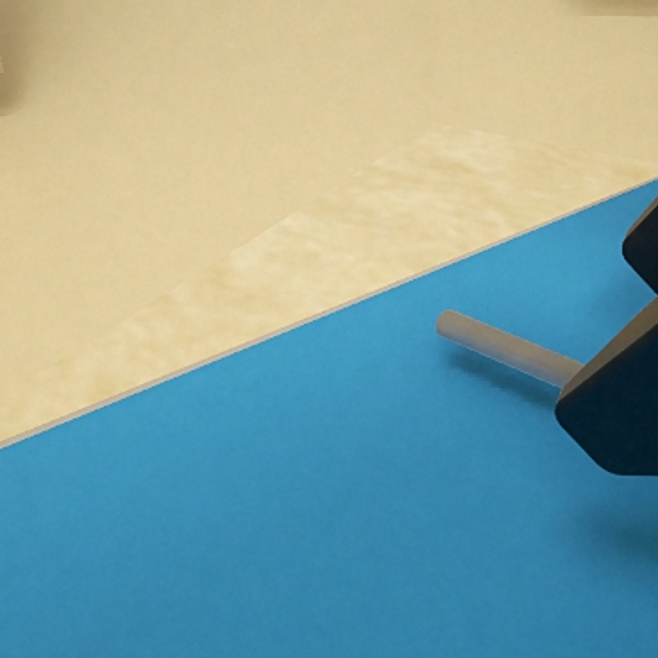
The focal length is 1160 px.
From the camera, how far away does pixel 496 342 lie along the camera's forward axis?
0.546 ft

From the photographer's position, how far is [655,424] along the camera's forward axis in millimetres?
120

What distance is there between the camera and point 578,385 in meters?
0.124

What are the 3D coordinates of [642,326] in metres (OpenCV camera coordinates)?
(0.032, 0.000, 0.116)

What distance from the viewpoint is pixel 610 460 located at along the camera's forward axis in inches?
5.05

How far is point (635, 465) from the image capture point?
126 mm

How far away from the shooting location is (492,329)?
0.552 ft

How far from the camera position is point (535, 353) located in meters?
0.162

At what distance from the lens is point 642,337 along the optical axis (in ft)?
0.373

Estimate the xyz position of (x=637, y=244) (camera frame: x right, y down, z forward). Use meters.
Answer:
(0.043, -0.012, 0.158)

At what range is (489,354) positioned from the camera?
16.8 centimetres
